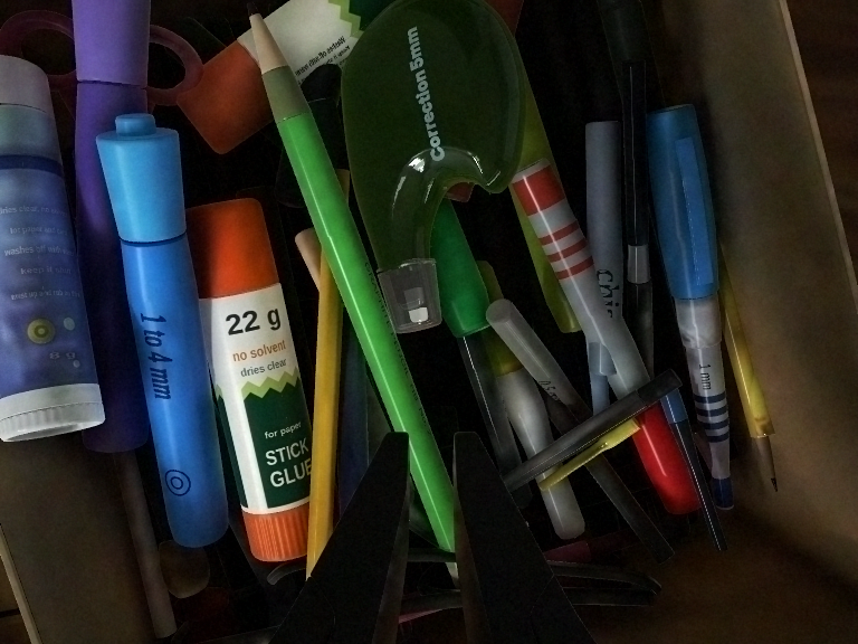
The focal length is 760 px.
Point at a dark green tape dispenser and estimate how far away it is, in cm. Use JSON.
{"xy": [430, 138], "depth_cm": 18.5}
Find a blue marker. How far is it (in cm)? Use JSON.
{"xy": [172, 295], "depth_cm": 18.4}
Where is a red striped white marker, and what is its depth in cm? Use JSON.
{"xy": [570, 247], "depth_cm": 20.9}
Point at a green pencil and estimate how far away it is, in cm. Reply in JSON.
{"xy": [373, 314], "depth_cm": 19.1}
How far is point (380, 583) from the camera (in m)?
0.106
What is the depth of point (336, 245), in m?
0.187
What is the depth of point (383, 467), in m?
0.126
